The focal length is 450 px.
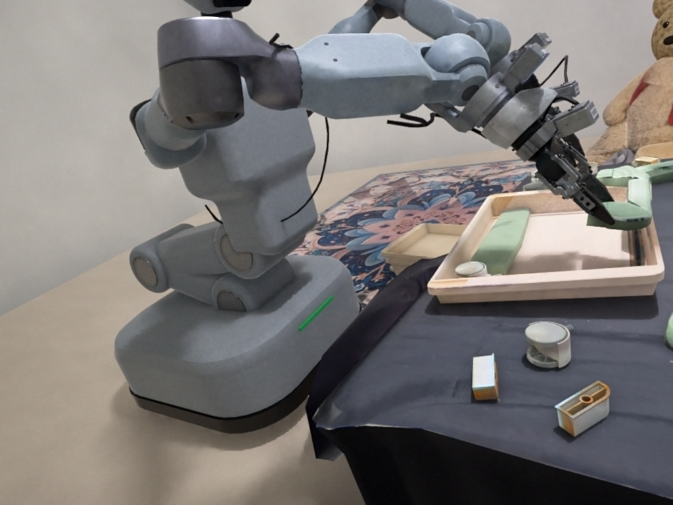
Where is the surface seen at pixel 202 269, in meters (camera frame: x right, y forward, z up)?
(-0.355, 1.197, -0.046)

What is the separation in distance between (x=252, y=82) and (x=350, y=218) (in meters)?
1.994

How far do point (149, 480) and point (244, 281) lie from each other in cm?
51.6

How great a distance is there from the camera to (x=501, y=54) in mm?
887

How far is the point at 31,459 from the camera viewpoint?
4.166 feet

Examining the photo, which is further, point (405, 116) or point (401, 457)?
point (405, 116)

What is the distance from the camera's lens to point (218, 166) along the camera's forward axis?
0.905 meters

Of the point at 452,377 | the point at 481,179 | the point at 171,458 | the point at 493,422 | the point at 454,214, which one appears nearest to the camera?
the point at 493,422

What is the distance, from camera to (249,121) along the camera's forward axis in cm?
90.5

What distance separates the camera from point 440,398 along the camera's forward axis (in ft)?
1.693

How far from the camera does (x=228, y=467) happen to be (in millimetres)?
1047

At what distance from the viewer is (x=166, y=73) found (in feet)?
1.642

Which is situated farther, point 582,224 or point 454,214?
point 454,214

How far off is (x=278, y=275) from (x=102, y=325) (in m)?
1.253

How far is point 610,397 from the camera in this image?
453 millimetres

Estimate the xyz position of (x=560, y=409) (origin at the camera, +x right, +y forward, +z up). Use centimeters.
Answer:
(21.0, 42.4, -14.7)

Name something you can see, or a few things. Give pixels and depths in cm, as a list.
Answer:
- white block (486, 369): 51.0 cm
- white caster wheel (545, 340): 50.2 cm
- long green bar (505, 242): 78.8 cm

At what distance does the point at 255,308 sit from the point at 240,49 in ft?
2.427
